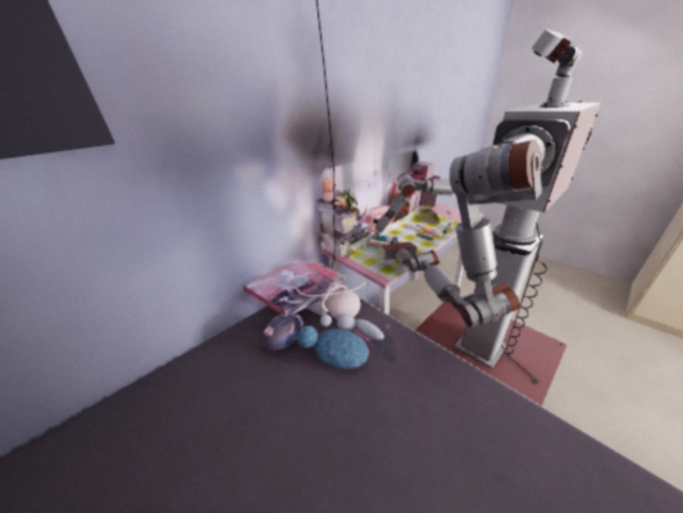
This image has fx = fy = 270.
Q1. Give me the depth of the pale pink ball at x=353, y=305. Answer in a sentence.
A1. Along the camera's viewing axis, the pale pink ball at x=353, y=305 is 109.6 centimetres out.

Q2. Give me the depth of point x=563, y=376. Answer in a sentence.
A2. Along the camera's viewing axis, point x=563, y=376 is 146.7 centimetres out.

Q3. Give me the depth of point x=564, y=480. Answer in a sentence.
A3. Along the camera's viewing axis, point x=564, y=480 is 64.8 centimetres out.

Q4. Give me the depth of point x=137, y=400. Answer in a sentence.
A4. Along the camera's viewing axis, point x=137, y=400 is 90.0 centimetres out.

